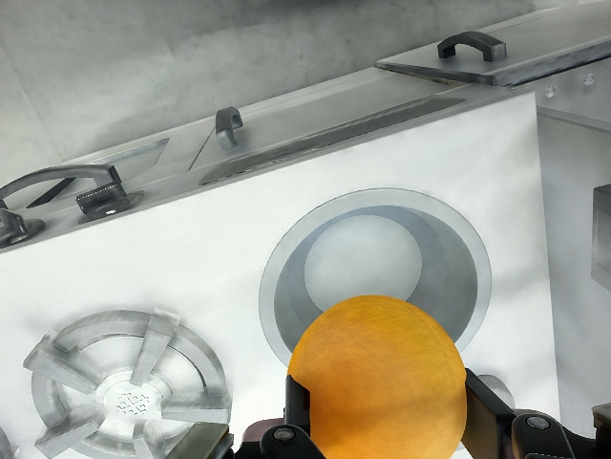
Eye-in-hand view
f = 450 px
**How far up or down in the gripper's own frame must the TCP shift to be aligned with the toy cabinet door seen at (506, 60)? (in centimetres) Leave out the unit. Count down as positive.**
-18

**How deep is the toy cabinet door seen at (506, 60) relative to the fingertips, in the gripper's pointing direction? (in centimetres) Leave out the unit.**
21

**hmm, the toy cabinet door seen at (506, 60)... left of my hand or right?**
right

